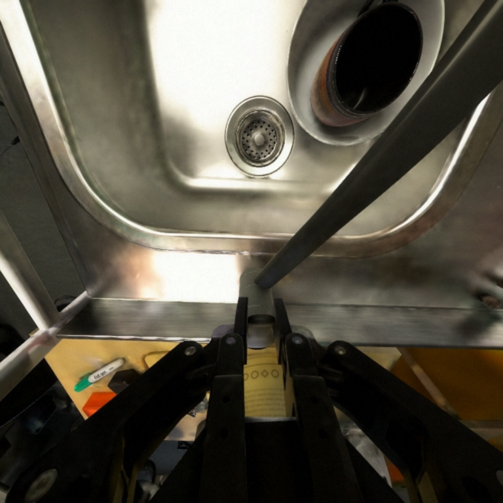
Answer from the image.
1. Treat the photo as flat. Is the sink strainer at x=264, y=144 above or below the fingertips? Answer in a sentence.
In the photo, the sink strainer at x=264, y=144 is above the fingertips.
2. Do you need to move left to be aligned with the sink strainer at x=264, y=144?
Nope.
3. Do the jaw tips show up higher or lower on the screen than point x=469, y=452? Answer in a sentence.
In the 2D image, the jaw tips appear higher than point x=469, y=452.
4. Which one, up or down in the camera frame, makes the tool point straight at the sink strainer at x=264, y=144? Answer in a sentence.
In the camera picture, the jaws need to travel toward the sink strainer at x=264, y=144 by going up.
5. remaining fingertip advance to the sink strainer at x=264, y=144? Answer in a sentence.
Depth-wise, along the approach, the sink strainer at x=264, y=144 lies in front of the fingers by 27.6 cm.
